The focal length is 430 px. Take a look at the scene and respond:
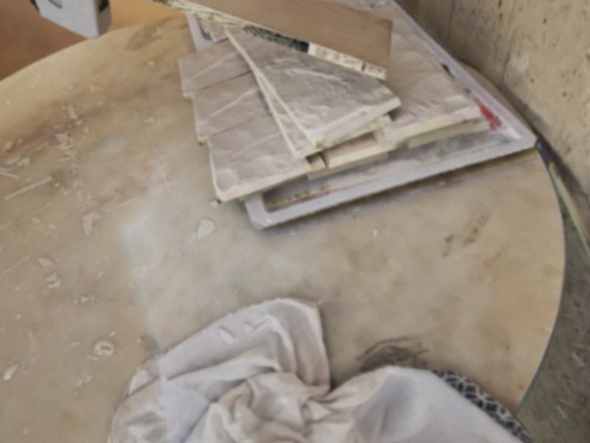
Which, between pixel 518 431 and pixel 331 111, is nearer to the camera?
pixel 518 431

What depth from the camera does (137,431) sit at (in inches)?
13.35

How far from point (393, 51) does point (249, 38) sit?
19.3 cm

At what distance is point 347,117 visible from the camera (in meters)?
0.447

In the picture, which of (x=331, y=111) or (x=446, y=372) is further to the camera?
(x=331, y=111)

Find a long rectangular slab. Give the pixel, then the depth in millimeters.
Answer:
(322, 29), 440 millimeters

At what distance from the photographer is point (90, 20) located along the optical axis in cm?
48.2

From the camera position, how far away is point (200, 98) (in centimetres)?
57.4

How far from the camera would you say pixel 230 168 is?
18.69 inches

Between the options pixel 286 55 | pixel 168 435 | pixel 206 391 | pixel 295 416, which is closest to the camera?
pixel 295 416

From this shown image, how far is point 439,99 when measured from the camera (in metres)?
0.477

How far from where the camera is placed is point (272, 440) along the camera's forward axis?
0.296 metres

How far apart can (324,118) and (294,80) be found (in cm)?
8.3

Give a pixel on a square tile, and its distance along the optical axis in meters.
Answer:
(246,161), 0.477 meters

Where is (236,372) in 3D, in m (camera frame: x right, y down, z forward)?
(-0.050, 0.126, 0.358)

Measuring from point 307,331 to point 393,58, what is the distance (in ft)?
1.165

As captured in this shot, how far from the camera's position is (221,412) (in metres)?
0.327

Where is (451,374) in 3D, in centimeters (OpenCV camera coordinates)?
(12.4, 12.1, 34.1)

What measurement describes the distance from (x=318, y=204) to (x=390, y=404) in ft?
0.709
